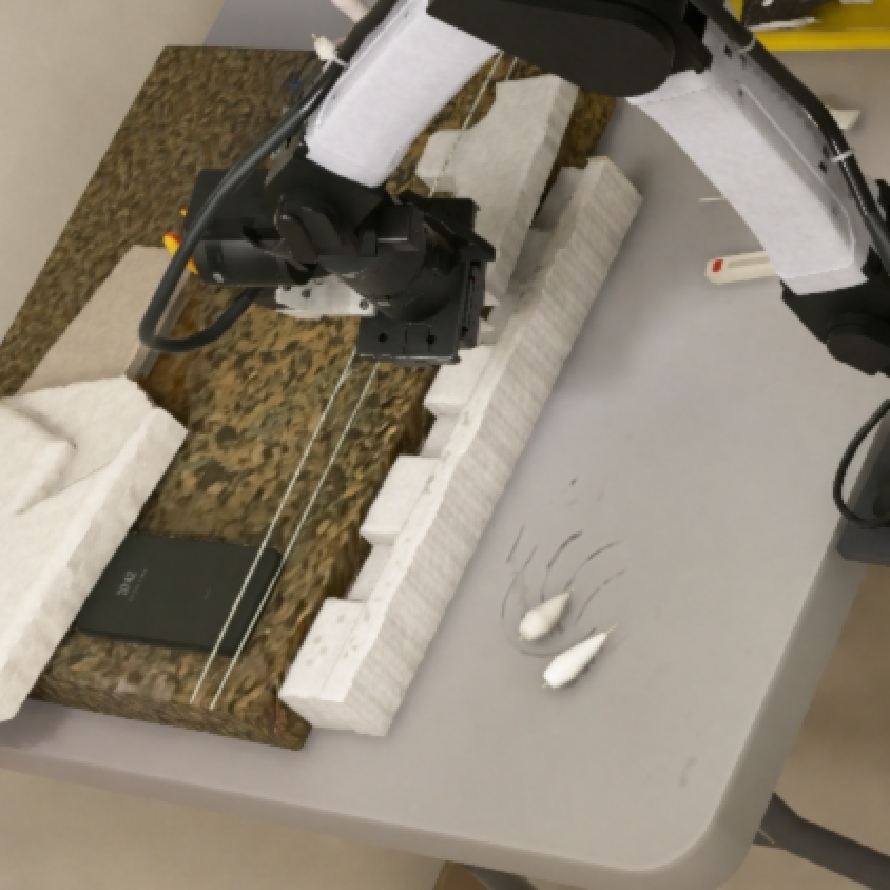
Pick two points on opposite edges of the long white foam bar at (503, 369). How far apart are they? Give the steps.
Actual span: about 41.6 cm
Edge pixels: (325, 727), (609, 158)
Span in the image = sqrt((609 - 325)^2 + (727 - 158)^2) = 636 px
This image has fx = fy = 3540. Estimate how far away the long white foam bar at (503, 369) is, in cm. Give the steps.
Depth = focal length * actual span / span in the image = 3540 * 41.6 / 636 = 231.5 cm
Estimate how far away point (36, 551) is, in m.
2.318
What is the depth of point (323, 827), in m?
2.202
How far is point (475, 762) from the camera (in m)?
2.120
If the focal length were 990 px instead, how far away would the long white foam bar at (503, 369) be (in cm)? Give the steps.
Depth = focal length * actual span / span in the image = 990 * 41.6 / 636 = 64.8 cm
